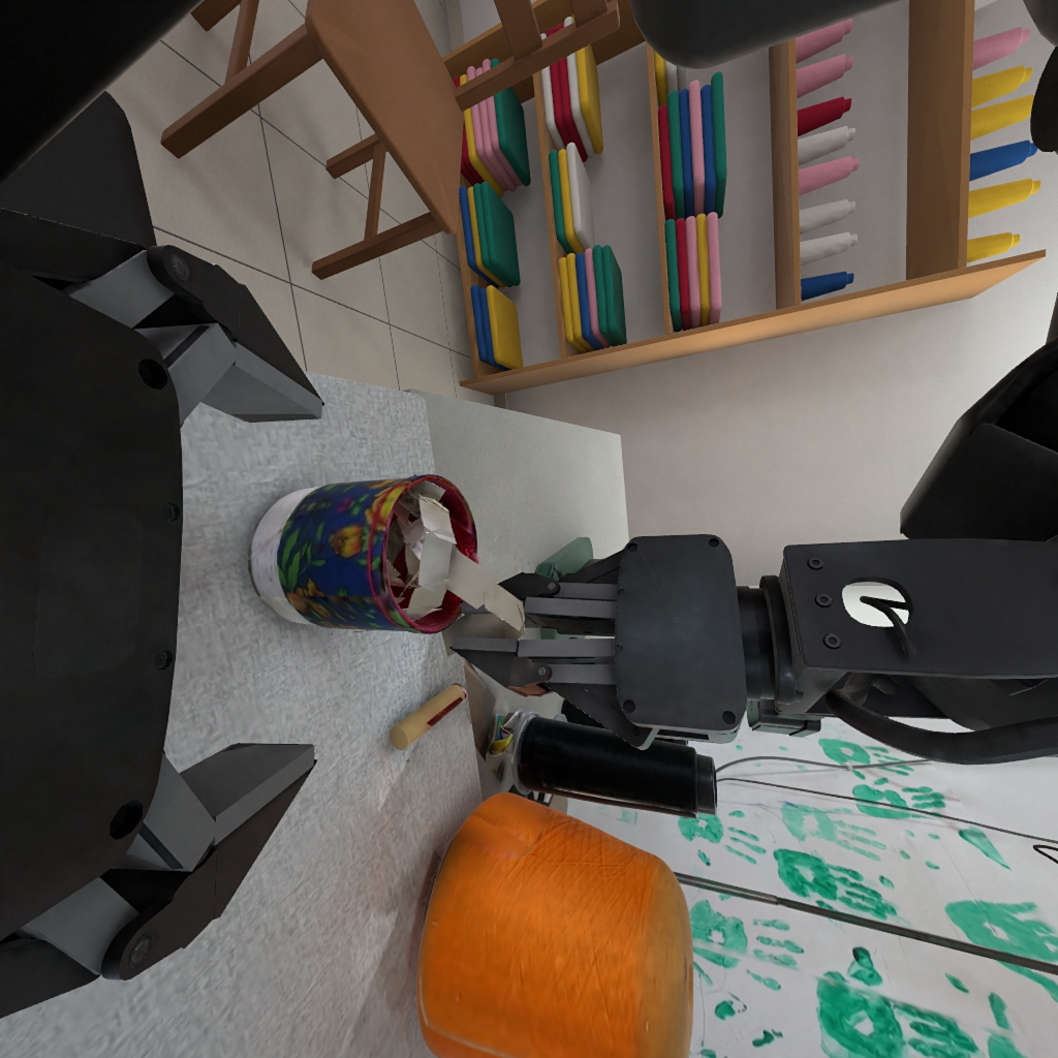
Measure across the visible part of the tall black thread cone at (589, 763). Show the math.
Actual span: about 18.7 cm
Opposite edges: (517, 750), (716, 787)
Apparent span = sqrt((716 - 517)^2 + (787 - 750)^2) = 202 px
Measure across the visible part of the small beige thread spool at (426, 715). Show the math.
Actual span: about 7.1 cm
Opposite edges: (392, 743), (462, 686)
Apparent span = sqrt((462 - 392)^2 + (743 - 686)^2) = 90 px
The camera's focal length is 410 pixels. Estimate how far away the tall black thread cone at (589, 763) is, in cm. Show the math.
Depth = focal length * actual span / apparent span = 410 * 18.7 / 202 = 38.0 cm
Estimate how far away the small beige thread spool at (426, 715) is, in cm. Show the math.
Depth = focal length * actual span / apparent span = 410 * 7.1 / 90 = 32.3 cm
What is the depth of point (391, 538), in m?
0.24
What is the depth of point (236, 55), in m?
0.78
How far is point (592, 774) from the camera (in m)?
0.39
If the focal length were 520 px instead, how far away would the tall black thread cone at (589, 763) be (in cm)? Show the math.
Depth = focal length * actual span / apparent span = 520 * 18.7 / 202 = 48.1 cm
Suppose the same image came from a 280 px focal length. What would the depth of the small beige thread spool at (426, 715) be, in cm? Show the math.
Depth = focal length * actual span / apparent span = 280 * 7.1 / 90 = 22.1 cm
